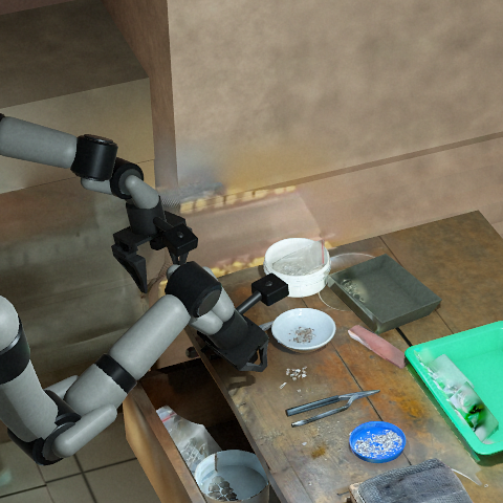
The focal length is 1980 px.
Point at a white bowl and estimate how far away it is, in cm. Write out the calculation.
Pixel: (305, 321)
Endpoints: (271, 330), (335, 330)
Size in pixels = 335 - 271 = 64 px
Actual size ≈ 10.0 cm
Depth = focal length * actual size / size in pixels = 1980 * 10.0 / 64 = 309.4 cm
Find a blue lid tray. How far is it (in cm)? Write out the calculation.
Pixel: (359, 433)
Endpoints: (350, 442), (405, 442)
Size in pixels = 405 - 350 = 55 px
Actual size ≈ 8.1 cm
Depth = focal length * actual size / size in pixels = 1980 * 8.1 / 55 = 291.6 cm
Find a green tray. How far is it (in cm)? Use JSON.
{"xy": [489, 368], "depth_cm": 306.5}
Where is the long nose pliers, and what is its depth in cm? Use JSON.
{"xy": [319, 403], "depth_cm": 298.9}
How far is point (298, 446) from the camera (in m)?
2.927
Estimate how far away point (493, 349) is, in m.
3.094
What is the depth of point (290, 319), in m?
3.142
